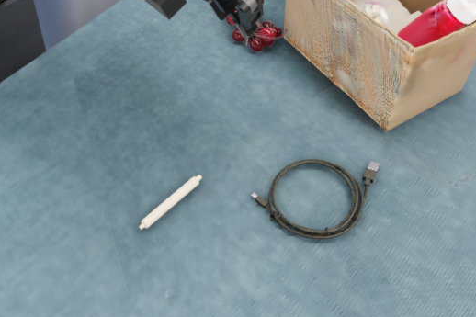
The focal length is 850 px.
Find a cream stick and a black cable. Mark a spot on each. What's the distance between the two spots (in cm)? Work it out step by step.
Cream stick: pixel (154, 215), depth ≈ 97.5 cm
Black cable: pixel (369, 175), depth ≈ 100.3 cm
Gap across the image ≈ 25.7 cm
Depth gap = 100.3 - 97.5 = 2.8 cm
Distance = √(gap across the image² + depth gap²) = √(25.7² + 2.8²) = 25.9 cm
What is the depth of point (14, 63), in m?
1.33
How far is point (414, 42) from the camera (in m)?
1.01
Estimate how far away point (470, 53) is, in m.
1.02
